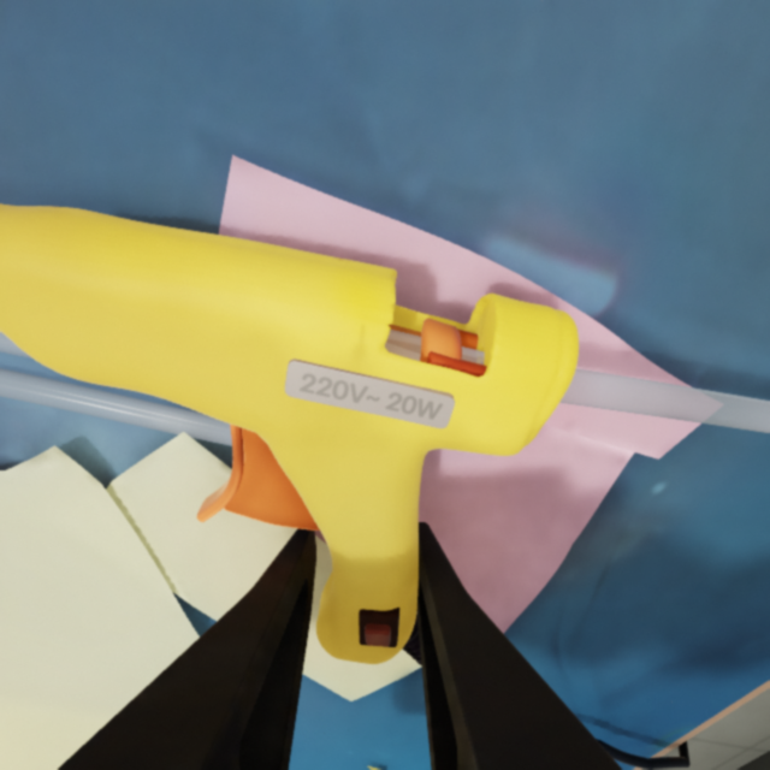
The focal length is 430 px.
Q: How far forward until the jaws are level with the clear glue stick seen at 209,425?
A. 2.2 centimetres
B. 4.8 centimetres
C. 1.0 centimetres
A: C
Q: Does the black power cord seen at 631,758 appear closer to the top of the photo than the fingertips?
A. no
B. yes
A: A
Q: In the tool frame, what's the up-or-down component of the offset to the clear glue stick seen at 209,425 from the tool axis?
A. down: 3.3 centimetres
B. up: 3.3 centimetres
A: B
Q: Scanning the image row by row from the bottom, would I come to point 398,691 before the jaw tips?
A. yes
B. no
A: A
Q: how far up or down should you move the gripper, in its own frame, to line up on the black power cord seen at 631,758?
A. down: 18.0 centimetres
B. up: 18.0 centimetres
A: A
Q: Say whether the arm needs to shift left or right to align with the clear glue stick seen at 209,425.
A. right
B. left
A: B
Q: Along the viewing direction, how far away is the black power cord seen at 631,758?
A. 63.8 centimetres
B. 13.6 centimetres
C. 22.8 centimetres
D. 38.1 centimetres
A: C
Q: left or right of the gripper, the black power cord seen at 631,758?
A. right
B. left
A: A
